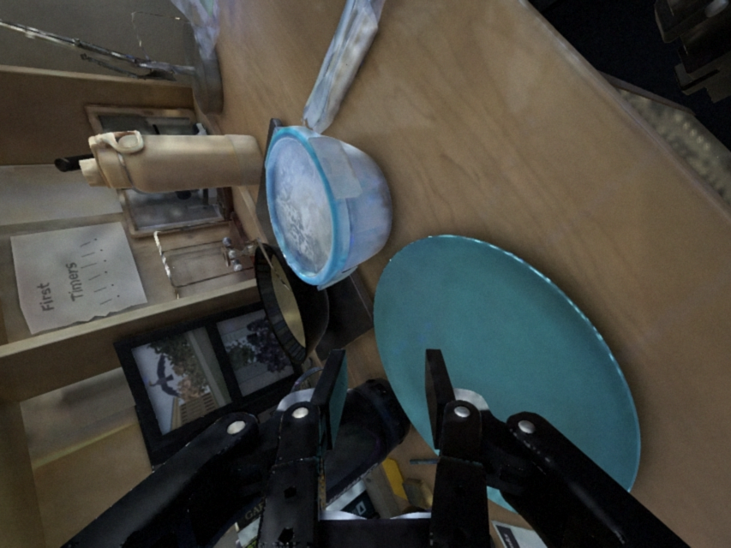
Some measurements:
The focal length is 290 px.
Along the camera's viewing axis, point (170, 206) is 88.6 cm out.
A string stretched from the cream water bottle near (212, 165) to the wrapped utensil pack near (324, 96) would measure 29.9 cm.
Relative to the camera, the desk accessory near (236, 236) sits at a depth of 82.9 cm.
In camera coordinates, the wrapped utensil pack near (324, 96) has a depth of 34.6 cm.
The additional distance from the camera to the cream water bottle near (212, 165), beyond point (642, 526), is 49.4 cm.
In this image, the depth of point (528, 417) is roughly 8.8 cm.
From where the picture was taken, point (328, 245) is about 30.1 cm away.
